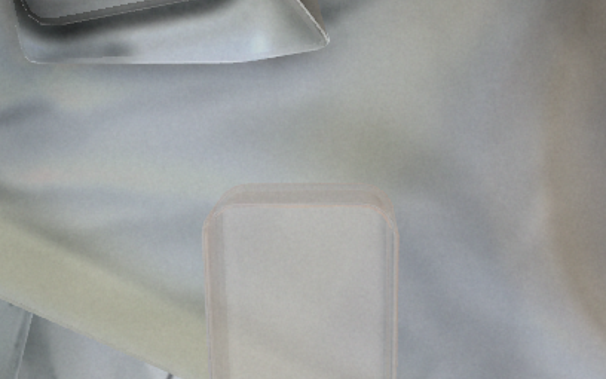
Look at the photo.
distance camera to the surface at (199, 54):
4.8 in
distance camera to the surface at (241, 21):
4.7 in
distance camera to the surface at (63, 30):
4.8 in
